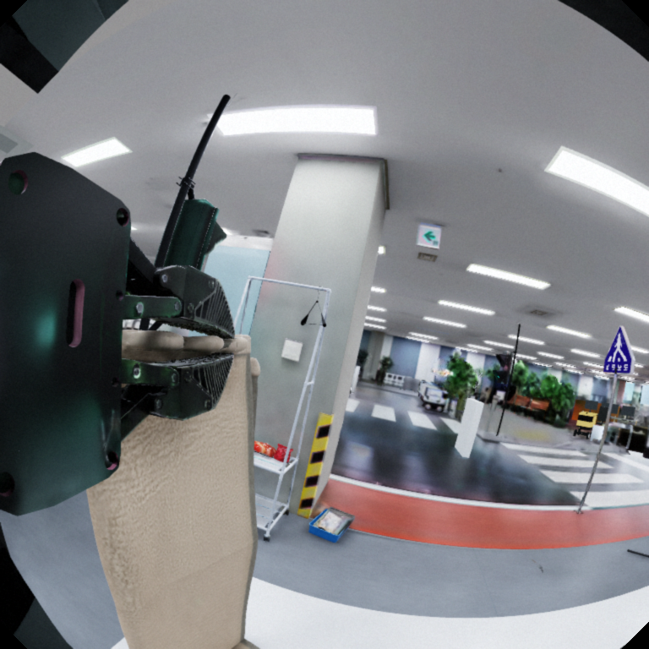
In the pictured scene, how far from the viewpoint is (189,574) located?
0.165 m

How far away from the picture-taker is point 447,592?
110.7 centimetres

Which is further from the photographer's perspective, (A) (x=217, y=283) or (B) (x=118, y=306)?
(A) (x=217, y=283)

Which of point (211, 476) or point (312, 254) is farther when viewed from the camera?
point (312, 254)

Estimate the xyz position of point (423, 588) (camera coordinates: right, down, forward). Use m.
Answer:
(0.547, 1.456, 1.159)

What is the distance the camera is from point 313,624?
292mm

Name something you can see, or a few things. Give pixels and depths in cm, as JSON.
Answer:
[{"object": "rack", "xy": [262, 460], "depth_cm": 167.6}]

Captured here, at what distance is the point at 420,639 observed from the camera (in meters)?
0.265

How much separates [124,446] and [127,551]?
0.070 m

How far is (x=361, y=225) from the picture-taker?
2015 mm

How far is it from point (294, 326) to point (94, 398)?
77.62 inches

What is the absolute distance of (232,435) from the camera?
0.781 feet

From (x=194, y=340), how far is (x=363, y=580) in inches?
69.41

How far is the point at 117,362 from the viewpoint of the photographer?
2.77 inches

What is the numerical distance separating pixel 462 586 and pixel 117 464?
2.014m

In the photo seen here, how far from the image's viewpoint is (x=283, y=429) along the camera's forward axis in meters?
1.955

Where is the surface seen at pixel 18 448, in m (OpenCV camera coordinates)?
(-0.063, 0.026, 0.036)

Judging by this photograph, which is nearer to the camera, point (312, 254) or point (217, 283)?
point (217, 283)
